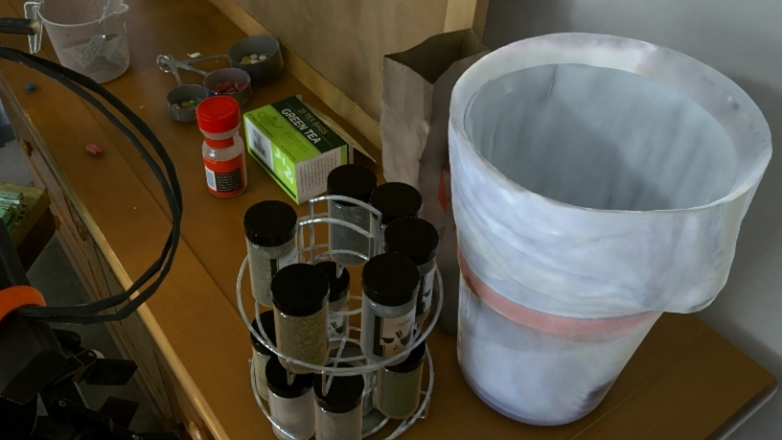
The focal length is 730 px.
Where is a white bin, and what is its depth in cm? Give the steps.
Position in the image: (655, 169)
Edges: (605, 34), (619, 373)
Apparent span = √((619 - 605)² + (373 - 34)²) = 339 px
Real span ≈ 30.2 cm
Depth = focal length × real span / apparent span = 730 × 30.2 / 339 = 65.0 cm
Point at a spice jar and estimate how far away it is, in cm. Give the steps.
Position in the image: (392, 318)
Edges: (361, 307), (415, 308)
Apparent span = √((415 - 361)² + (308 - 307)²) = 54 px
Real span ≈ 4.3 cm
Depth = focal length × real span / apparent span = 730 × 4.3 / 54 = 58.1 cm
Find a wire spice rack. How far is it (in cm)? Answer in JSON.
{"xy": [374, 420], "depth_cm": 72.2}
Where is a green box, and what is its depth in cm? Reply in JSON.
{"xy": [309, 155], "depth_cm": 92.9}
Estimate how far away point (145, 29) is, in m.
1.300
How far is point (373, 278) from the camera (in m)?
0.560
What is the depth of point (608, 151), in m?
0.694
